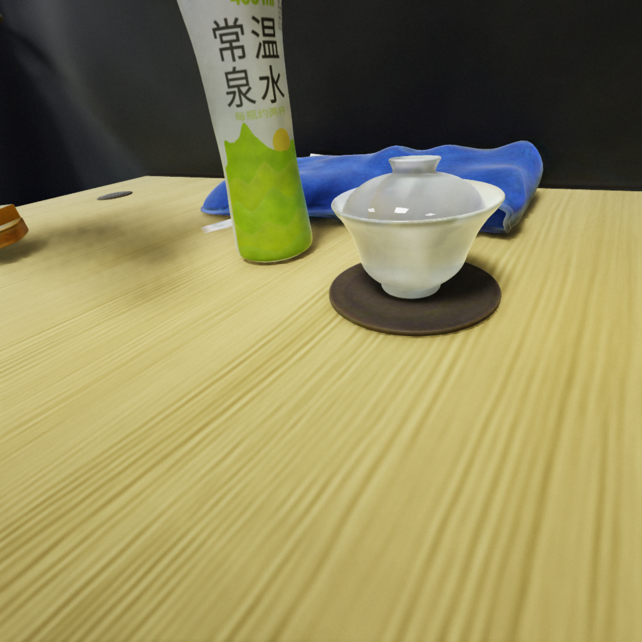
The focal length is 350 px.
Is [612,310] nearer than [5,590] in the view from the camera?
No

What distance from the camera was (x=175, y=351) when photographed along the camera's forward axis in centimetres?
19.0

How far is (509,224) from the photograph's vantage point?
26.0 cm

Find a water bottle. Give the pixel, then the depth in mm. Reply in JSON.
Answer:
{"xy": [243, 71], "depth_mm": 212}

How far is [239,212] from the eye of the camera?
0.260 metres

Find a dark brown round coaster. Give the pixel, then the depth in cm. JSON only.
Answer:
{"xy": [471, 293], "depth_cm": 20.1}

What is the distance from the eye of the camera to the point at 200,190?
57.7 centimetres

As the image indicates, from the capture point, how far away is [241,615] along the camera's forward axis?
0.288ft

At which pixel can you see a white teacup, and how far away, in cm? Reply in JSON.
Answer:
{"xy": [400, 255], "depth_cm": 17.3}

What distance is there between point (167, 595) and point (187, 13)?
27.5 centimetres

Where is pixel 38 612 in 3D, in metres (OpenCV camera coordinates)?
(-0.074, 0.077, 0.093)

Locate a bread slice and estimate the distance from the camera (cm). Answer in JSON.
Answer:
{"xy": [12, 232], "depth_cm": 35.5}

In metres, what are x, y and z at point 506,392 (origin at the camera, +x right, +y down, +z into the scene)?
(0.074, 0.028, 0.140)

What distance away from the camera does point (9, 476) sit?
13.1cm

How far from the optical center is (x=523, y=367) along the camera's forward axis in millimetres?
151

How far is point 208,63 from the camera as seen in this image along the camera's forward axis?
8.43 inches

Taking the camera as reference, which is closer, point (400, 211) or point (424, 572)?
point (424, 572)

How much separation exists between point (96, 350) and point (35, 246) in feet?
0.975

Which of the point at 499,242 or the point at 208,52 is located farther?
the point at 499,242

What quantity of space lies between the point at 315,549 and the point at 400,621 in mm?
26

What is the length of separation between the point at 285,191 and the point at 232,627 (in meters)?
0.238
